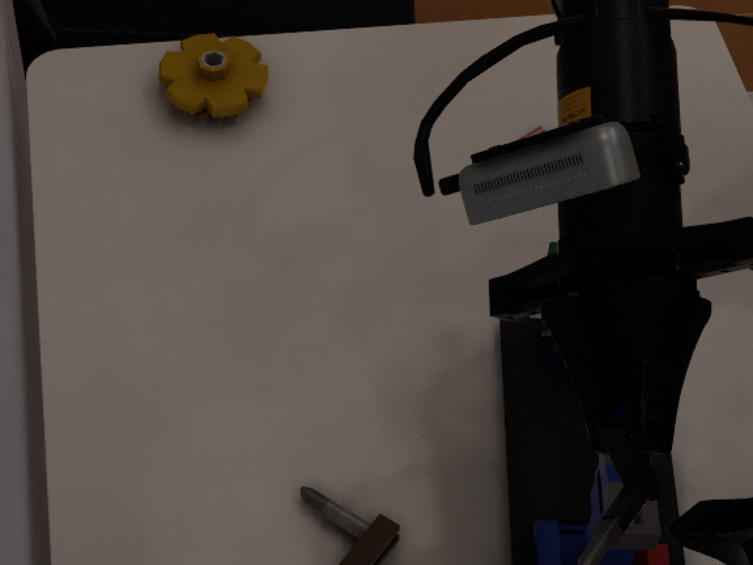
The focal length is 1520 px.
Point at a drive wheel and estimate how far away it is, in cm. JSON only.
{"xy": [207, 63], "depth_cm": 121.9}
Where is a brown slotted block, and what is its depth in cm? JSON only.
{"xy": [373, 547], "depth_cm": 97.5}
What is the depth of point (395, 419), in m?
1.059
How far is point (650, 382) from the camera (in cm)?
67.0
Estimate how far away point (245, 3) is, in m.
1.736
